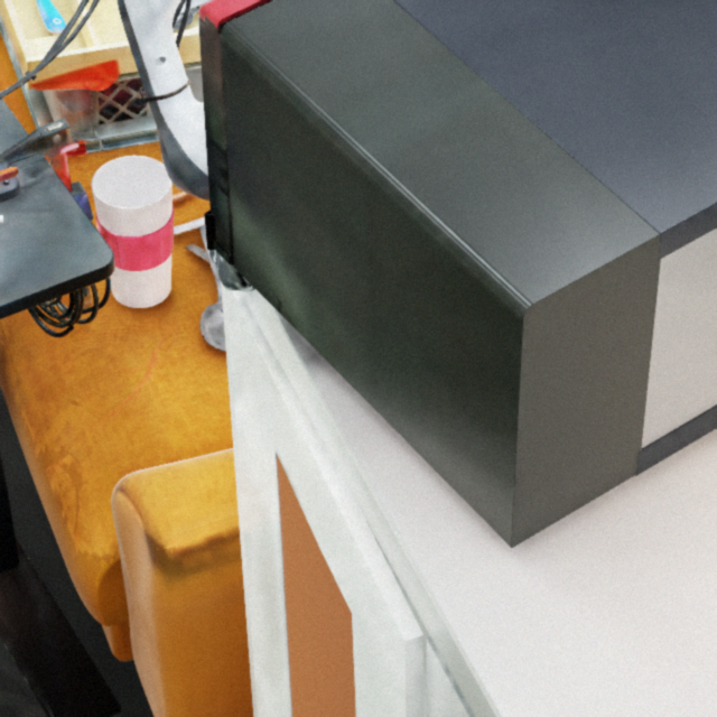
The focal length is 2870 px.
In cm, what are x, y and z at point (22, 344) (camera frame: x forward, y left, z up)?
(325.7, 38.1, 1.6)

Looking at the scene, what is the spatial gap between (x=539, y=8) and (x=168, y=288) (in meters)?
1.150

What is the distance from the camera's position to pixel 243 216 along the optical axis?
2287 millimetres

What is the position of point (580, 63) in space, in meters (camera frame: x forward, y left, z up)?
(2.127, -0.165, 0.219)

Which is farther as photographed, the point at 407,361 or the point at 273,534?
the point at 273,534

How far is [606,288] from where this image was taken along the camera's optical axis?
2.007 metres

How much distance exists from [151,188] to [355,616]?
0.995 metres

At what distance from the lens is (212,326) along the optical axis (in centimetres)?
321.2

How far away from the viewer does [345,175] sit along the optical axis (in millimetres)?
2096

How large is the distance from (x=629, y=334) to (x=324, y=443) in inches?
13.74

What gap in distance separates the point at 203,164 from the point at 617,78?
996mm

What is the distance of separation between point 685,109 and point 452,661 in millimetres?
444

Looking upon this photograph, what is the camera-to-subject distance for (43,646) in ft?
11.113

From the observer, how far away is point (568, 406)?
2073mm

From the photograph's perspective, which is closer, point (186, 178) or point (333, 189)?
point (333, 189)

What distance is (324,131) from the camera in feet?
6.865

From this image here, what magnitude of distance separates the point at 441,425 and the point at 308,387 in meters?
0.193

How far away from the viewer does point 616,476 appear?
7.157ft

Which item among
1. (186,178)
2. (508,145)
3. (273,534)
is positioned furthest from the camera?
(186,178)

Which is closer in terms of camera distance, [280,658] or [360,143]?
[360,143]

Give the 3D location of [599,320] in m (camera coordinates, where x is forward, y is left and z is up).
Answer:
(2.028, -0.171, 0.027)

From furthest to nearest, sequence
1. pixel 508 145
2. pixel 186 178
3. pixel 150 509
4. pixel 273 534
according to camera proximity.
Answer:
pixel 186 178
pixel 150 509
pixel 273 534
pixel 508 145

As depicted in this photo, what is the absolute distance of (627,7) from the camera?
2.169m
